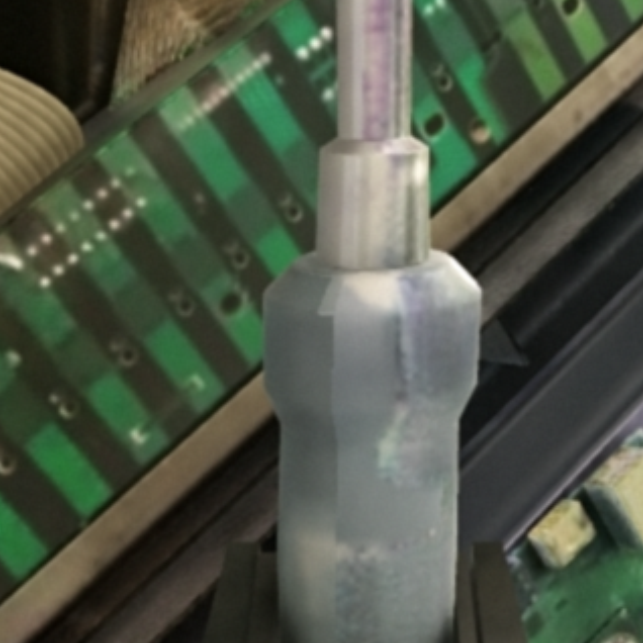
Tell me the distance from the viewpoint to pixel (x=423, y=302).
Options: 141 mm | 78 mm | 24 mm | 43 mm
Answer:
141 mm
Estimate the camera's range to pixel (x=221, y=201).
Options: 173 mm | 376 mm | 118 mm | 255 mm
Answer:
255 mm
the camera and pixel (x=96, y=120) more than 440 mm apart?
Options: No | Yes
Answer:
No
